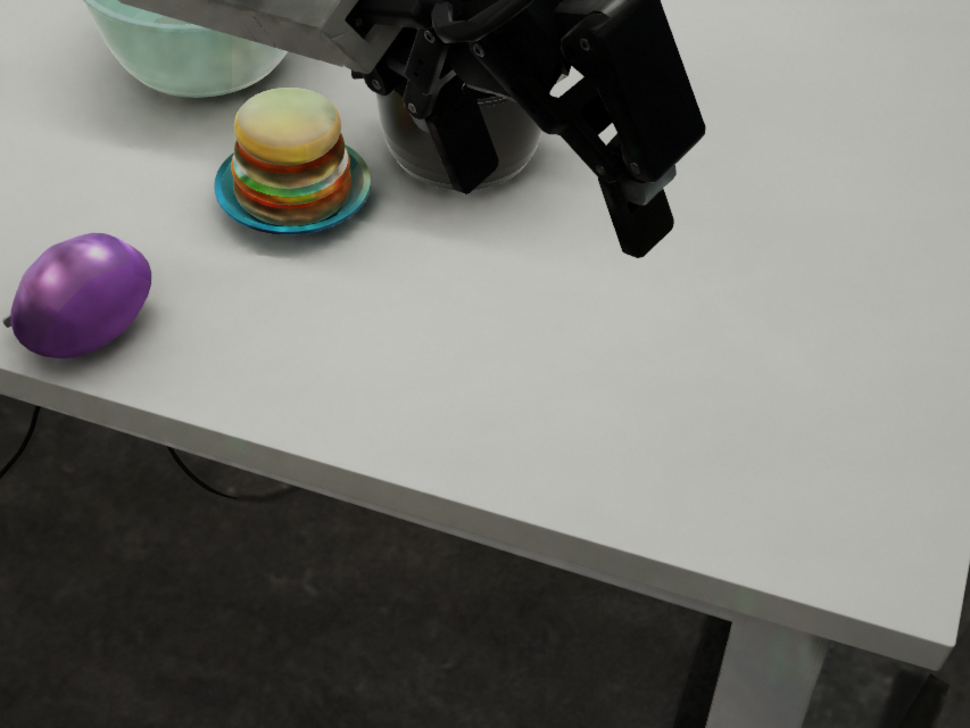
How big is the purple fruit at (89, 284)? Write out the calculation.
Physical span ≈ 8.0 cm
Opposite edges: (29, 350), (127, 243)
Span in pixels = √((127 - 29)² + (350 - 243)²) = 145 px
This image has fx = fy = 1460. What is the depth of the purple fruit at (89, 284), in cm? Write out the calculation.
Depth = focal length × physical span / span in pixels = 1460 × 8.0 / 145 = 80.6 cm
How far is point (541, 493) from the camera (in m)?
0.757
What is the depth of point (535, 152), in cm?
94.3
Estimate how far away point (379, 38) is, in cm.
38.0
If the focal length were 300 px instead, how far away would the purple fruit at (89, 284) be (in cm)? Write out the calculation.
Depth = focal length × physical span / span in pixels = 300 × 8.0 / 145 = 16.6 cm
